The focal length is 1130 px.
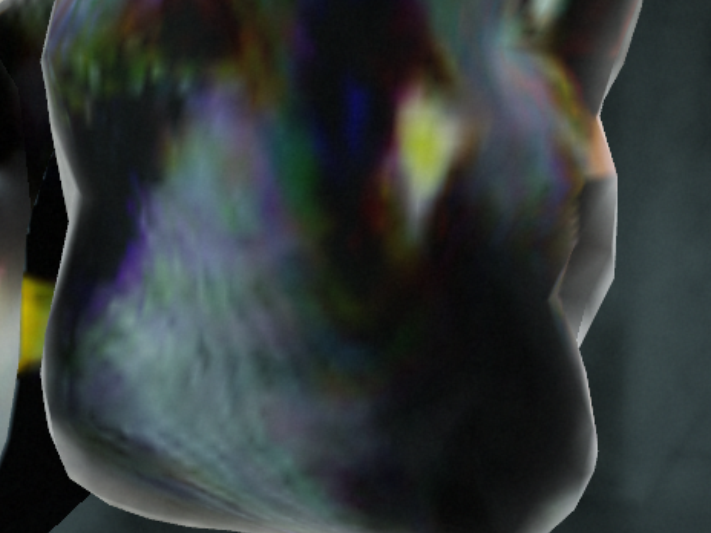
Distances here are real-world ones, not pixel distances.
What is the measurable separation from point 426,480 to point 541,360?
1.8 centimetres

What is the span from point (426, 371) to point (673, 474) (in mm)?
78

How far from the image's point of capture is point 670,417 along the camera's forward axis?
0.177m

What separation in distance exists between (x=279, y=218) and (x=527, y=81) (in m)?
0.028

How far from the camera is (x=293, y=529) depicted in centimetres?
12.9

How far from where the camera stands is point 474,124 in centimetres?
10.8

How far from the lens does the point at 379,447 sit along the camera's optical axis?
11.6 centimetres

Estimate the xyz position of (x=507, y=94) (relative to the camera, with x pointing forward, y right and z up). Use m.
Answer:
(0.111, 0.015, 0.017)

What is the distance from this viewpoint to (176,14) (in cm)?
11.4

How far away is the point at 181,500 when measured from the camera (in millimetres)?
128

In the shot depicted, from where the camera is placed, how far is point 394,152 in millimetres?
108

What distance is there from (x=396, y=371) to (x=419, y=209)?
16 millimetres

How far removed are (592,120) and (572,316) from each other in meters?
0.023

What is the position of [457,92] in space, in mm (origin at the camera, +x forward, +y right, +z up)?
(107, 10, 16)

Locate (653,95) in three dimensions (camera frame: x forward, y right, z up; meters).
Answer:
(0.163, 0.043, 0.025)

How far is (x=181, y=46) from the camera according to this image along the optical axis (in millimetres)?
115

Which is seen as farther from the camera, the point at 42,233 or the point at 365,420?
the point at 42,233

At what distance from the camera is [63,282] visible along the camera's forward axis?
12.6cm

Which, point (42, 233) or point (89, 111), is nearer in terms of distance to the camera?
point (89, 111)

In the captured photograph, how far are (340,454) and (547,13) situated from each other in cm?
4.9

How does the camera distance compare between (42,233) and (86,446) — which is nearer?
(86,446)
